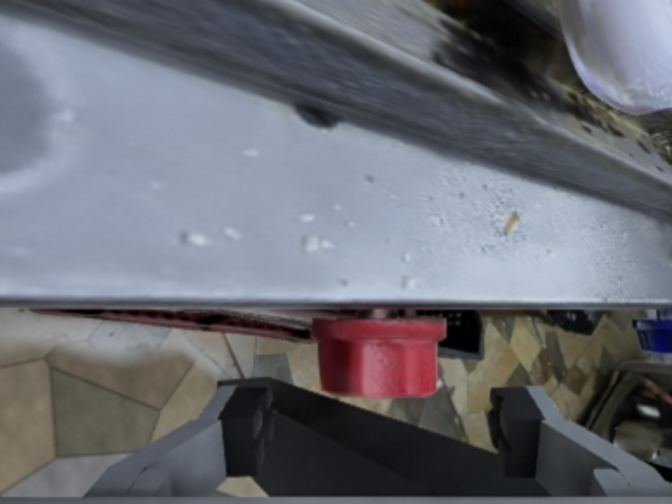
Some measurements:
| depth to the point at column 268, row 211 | 0.096m. |
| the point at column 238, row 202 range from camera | 0.093m. |
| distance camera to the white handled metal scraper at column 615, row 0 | 0.069m. |
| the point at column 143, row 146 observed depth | 0.085m. |
